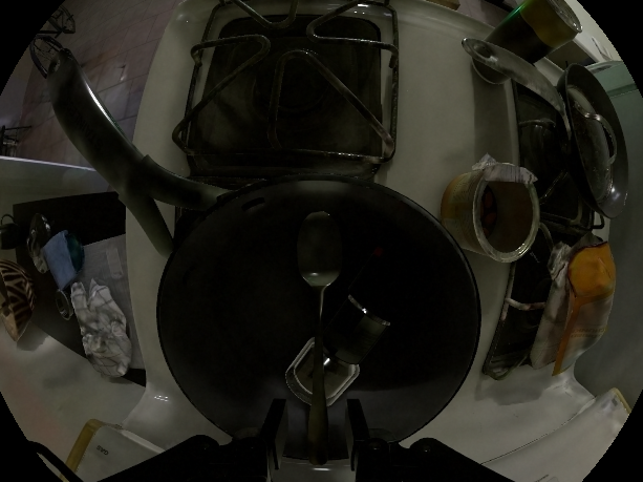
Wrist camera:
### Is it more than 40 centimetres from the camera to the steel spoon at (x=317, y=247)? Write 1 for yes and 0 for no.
0

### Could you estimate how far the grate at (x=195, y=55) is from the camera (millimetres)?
179 millimetres.

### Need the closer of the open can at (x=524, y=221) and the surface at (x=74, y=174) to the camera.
Pretty sure it's the open can at (x=524, y=221).

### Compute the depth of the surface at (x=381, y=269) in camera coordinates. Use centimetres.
14.2 centimetres, roughly.

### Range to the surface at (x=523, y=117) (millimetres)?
227 millimetres.

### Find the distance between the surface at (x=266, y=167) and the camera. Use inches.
It's roughly 9.1 inches from the lens.

